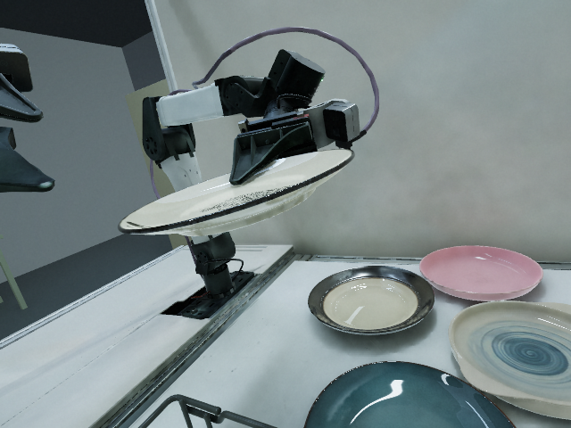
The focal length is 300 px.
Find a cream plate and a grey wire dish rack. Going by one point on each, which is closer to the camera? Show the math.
Cream plate: pixel (222, 206), depth: about 27.0 cm
Grey wire dish rack: pixel (235, 418), depth: about 20.6 cm
Comparison: 20.6 < 27.0
Closer to the camera: grey wire dish rack
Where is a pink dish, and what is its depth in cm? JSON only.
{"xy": [467, 278], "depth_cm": 59.2}
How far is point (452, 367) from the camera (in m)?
0.406
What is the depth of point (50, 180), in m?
0.245
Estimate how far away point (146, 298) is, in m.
0.788
